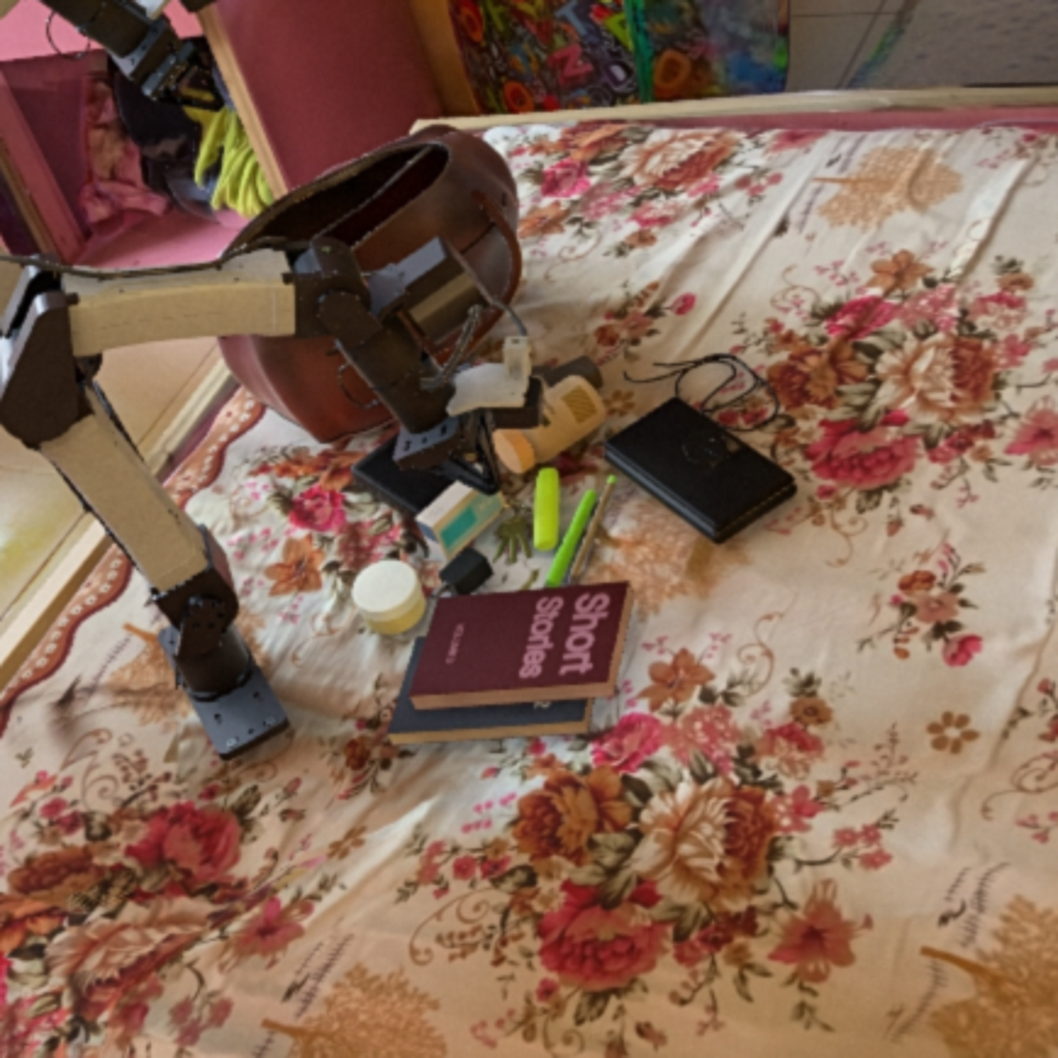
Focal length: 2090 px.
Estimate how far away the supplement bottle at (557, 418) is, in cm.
209.0
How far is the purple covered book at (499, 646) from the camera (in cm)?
189.6
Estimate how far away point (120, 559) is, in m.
2.10
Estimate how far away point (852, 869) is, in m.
1.54
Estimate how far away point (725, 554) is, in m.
1.85
